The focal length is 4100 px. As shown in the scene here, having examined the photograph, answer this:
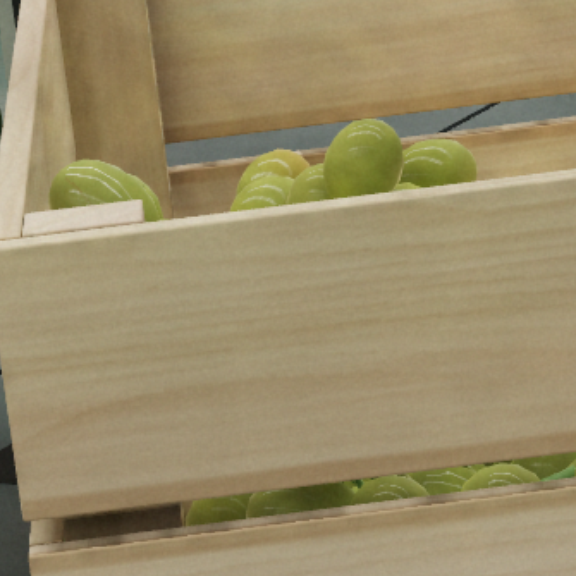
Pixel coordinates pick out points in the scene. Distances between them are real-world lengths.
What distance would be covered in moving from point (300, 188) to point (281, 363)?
0.651 ft

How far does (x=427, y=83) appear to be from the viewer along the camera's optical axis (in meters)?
1.227

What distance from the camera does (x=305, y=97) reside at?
1227mm

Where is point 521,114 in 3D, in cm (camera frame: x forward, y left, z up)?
(156.9, -9.0, 6.7)

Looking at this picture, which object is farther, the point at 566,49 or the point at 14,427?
the point at 566,49

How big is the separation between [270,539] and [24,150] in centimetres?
12.6

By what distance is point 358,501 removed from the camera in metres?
0.904

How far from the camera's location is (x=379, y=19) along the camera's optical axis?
1.222m

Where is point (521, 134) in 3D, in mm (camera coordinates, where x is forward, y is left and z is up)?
(1232, -70, 46)

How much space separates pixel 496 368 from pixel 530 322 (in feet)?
0.041

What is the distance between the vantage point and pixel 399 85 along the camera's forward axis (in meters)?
1.227

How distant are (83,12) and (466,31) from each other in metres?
0.116

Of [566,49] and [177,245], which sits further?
[566,49]

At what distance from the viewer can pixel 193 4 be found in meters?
1.219

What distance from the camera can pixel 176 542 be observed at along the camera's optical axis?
0.883 m

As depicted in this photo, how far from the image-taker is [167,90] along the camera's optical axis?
1225 millimetres

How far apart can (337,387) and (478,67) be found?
36.5cm

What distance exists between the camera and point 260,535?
0.883 m

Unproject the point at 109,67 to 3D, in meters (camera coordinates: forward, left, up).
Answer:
(1.202, 0.052, 0.065)

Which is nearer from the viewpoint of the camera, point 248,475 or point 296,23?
point 248,475

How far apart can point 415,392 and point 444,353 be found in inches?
0.42
